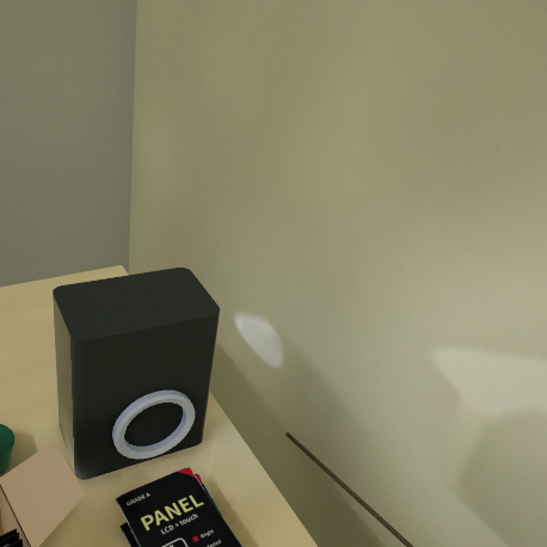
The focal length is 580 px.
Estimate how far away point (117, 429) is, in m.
0.63
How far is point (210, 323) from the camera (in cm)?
62.2
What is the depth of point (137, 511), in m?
0.58
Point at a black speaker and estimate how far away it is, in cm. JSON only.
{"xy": [106, 394], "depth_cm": 60.4}
